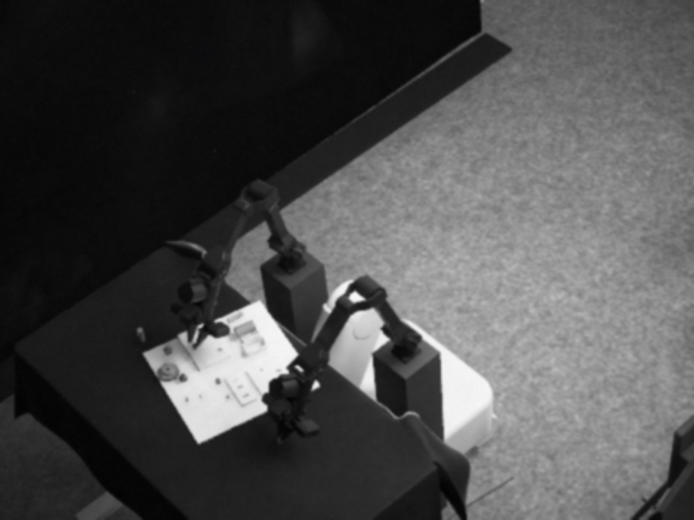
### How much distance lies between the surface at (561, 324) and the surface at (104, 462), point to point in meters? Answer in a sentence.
The 3D distance between the surface at (561, 324) and the surface at (104, 462) comes to 1.85 m.

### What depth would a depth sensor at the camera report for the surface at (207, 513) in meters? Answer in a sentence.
The z-distance from the camera to the surface at (207, 513) is 4.16 m.

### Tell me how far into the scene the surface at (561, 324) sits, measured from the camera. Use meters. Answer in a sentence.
Relative to the camera, the surface at (561, 324) sits at a depth of 5.55 m.

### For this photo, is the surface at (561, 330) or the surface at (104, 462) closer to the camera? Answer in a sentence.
Comparing the surface at (561, 330) with the surface at (104, 462), the nearer to the camera is the surface at (104, 462).

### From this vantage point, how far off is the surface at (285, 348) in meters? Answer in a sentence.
As far as I can tell, the surface at (285, 348) is 4.52 m from the camera.

